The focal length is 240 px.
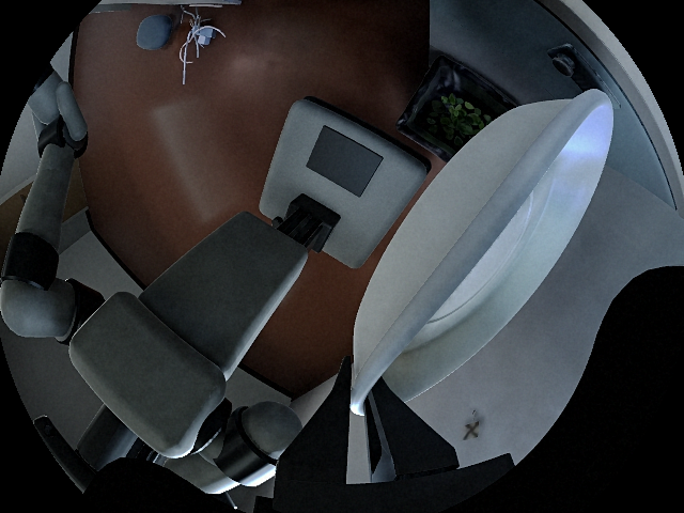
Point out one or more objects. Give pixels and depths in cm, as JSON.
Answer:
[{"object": "black trash bin", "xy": [442, 80], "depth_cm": 46.0}, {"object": "wide white bowl", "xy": [490, 226], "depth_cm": 4.9}]

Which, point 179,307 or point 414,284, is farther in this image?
point 179,307

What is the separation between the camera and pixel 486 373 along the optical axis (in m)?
0.470

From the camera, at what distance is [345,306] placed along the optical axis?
4.379ft

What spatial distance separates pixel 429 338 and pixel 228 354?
24.1cm

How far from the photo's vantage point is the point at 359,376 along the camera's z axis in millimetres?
82

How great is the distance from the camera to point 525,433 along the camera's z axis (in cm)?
26.9

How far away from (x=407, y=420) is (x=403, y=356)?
0.170m

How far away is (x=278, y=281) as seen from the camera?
0.372 meters

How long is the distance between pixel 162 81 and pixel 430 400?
6.282 feet

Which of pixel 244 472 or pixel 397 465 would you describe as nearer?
pixel 397 465

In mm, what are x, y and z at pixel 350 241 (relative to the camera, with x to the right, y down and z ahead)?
(28, -54, 838)

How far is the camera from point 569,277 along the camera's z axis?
0.367m

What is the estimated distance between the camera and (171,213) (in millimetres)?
1420

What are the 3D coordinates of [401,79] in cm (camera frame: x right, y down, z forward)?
(19.6, -58.3, 63.4)

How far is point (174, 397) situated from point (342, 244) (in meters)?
0.727

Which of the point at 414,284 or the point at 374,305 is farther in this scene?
the point at 374,305

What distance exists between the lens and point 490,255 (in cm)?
18.7
